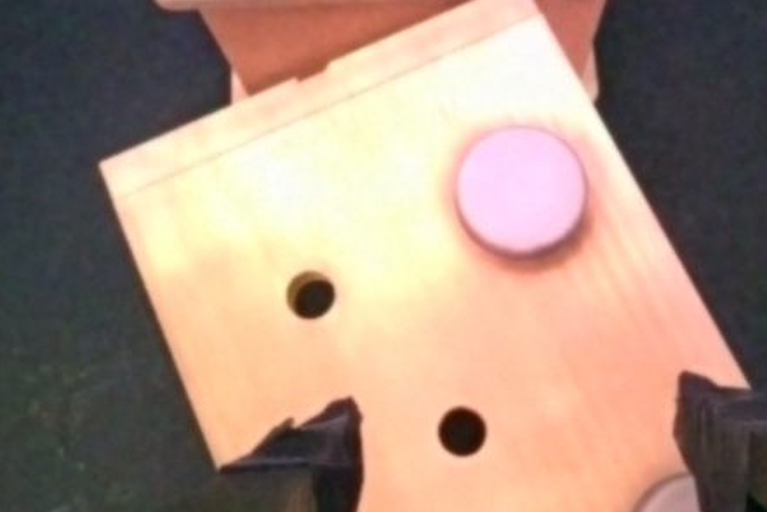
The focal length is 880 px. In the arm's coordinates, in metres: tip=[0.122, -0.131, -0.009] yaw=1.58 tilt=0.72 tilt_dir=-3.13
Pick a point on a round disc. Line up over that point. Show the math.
Round disc: pixel (538, 176)
Spot straight below the gripper: (497, 420)
Error right in the picture ~ 0.014 m
Error up in the picture ~ 0.059 m
Picture right, in the arm's axes = (cos(yaw), sin(yaw)) = (cos(1.58), sin(1.58)) = (-0.009, 1.000)
Picture up, in the arm's axes = (-sin(yaw), cos(yaw)) = (-1.000, -0.009)
Move = error right * picture right + error up * picture up = 0.014 * (-0.009, 1.000) + 0.059 * (-1.000, -0.009) = (-0.059, 0.013) m
Goal = tip + move = (0.122, -0.131) + (-0.059, 0.013) = (0.063, -0.118) m
Length of the move = sqrt((-0.059)**2 + 0.013**2) = 0.060 m
Lined up to begin with (within 0.02 m)? 0.060 >= 0.02, so no
